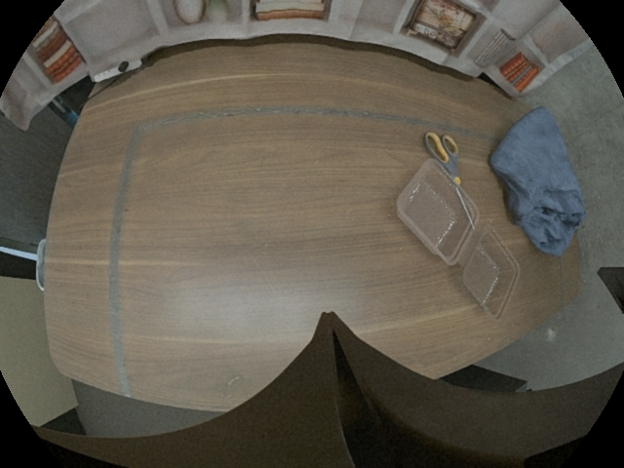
Depth estimate for the crumpled blue cloth at (555,189), please. Report lengths in centimetres. A rough figure will do. Answer: approximately 30cm
Range to point (235,385)? Report lengths in centimetres. A rough figure will do. Answer: approximately 26cm
Compute the depth of point (181,188) in camera coordinates. Report lengths in centimetres. A rough figure will do. Answer: approximately 31cm
